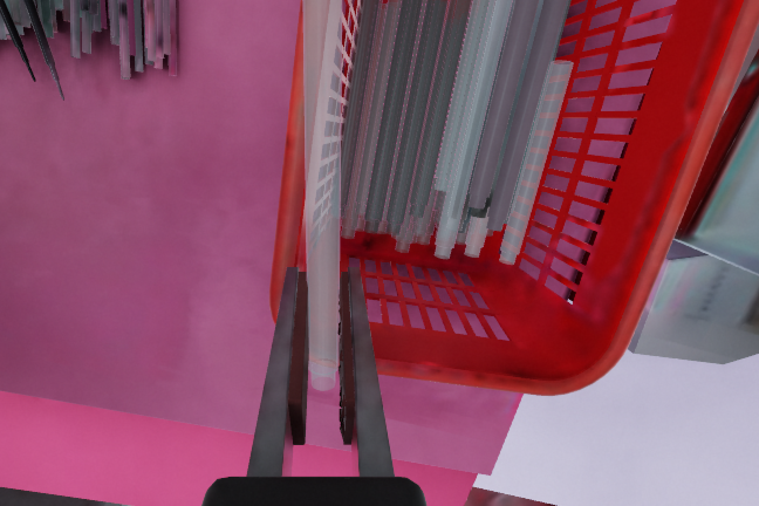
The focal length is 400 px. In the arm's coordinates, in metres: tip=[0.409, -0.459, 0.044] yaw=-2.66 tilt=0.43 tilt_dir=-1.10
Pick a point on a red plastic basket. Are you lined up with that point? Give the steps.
Red plastic basket: at (549, 354)
Spot straight below the gripper: (324, 231)
Offset right in the image ≈ 0.098 m
Offset up in the image ≈ -0.042 m
Image right, in the arm's axes = (cos(yaw), sin(yaw)) = (cos(-2.66), sin(-2.66)) = (-0.886, -0.463)
Image up, in the arm's axes = (-sin(yaw), cos(yaw)) = (0.463, -0.886)
Move = offset right × image right + offset up × image up = 0.098 × (-0.886, -0.463) + (-0.042) × (0.463, -0.886) = (-0.106, -0.008) m
Target = tip + move = (0.409, -0.459) + (-0.106, -0.008) = (0.303, -0.467) m
Distance to move = √((-0.106)² + (-0.008)²) = 0.106 m
Lined up (within 0.02 m)? 0.106 ≥ 0.02, so no
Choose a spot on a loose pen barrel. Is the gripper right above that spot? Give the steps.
Loose pen barrel: at (396, 196)
Spot straight below the gripper: (324, 231)
Offset right in the image ≈ 0.036 m
Offset up in the image ≈ 0.019 m
Image right, in the arm's axes = (cos(yaw), sin(yaw)) = (cos(-2.66), sin(-2.66)) = (-0.886, -0.463)
Image up, in the arm's axes = (-sin(yaw), cos(yaw)) = (0.463, -0.886)
Move = offset right × image right + offset up × image up = 0.036 × (-0.886, -0.463) + 0.019 × (0.463, -0.886) = (-0.023, -0.034) m
Target = tip + move = (0.409, -0.459) + (-0.023, -0.034) = (0.386, -0.493) m
Distance to move = √((-0.023)² + (-0.034)²) = 0.041 m
Lined up (within 0.02 m)? 0.041 ≥ 0.02, so no
